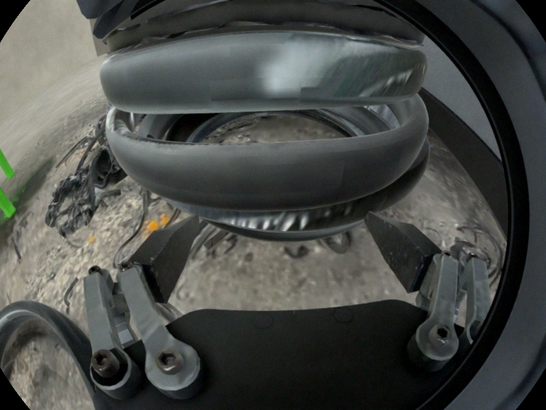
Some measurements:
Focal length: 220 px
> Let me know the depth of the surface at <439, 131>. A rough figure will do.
9 inches
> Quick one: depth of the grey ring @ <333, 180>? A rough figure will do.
3 inches
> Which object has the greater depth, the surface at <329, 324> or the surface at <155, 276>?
The surface at <155, 276>
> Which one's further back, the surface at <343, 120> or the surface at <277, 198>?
The surface at <343, 120>
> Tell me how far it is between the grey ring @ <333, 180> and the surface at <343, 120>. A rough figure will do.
11 inches
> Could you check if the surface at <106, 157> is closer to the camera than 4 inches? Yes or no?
No
